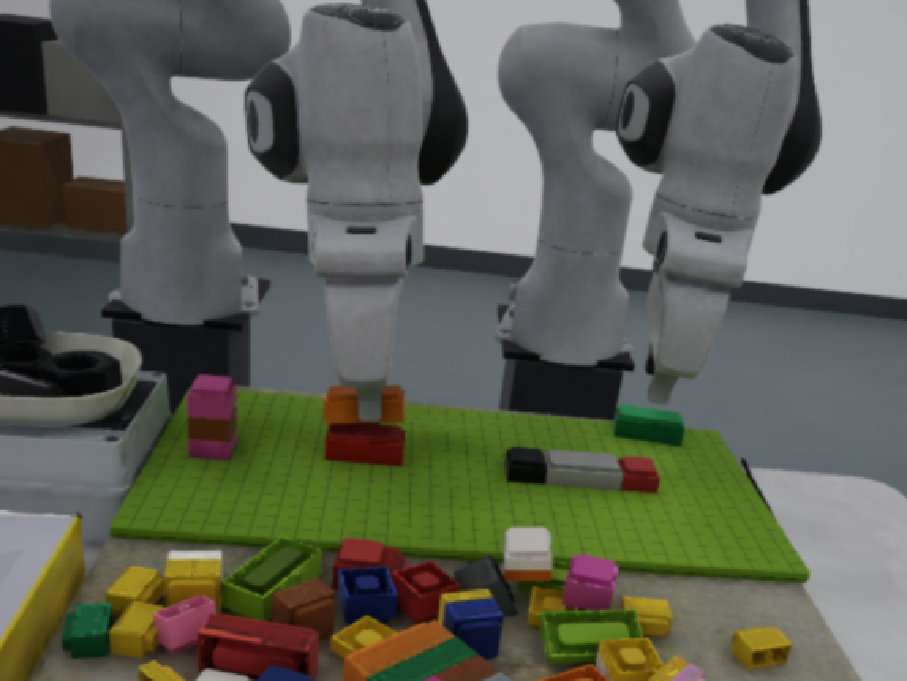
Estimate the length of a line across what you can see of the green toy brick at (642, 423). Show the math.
Real size ≈ 6.5 cm
Edge pixels: (614, 419), (684, 430)
Size in the image = √((684 - 614)² + (430 - 419)²) = 71 px
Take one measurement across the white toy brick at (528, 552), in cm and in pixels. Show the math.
Real size ≈ 3.6 cm
Edge pixels: (528, 528), (528, 581)
Size in the image = 581 - 528 = 53 px
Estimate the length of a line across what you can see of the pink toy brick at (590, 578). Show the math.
Real size ≈ 3.6 cm
Edge pixels: (584, 609), (595, 557)
Size in the image = √((595 - 584)² + (609 - 557)²) = 53 px
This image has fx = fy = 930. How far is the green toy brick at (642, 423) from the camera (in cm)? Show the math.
Depth = focal length × real size / size in the image = 930 × 6.5 / 71 = 85.1 cm
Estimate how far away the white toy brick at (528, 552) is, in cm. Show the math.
Depth = focal length × real size / size in the image = 930 × 3.6 / 53 = 63.2 cm
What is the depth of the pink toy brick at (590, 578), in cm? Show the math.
Depth = focal length × real size / size in the image = 930 × 3.6 / 53 = 63.2 cm
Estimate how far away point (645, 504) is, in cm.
76.6
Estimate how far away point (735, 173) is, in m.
0.73
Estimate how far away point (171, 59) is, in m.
1.03
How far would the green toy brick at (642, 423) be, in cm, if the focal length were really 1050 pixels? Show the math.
Depth = focal length × real size / size in the image = 1050 × 6.5 / 71 = 96.1 cm
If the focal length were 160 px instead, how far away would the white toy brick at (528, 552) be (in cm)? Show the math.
Depth = focal length × real size / size in the image = 160 × 3.6 / 53 = 10.9 cm
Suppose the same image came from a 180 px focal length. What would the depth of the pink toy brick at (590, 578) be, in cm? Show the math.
Depth = focal length × real size / size in the image = 180 × 3.6 / 53 = 12.2 cm
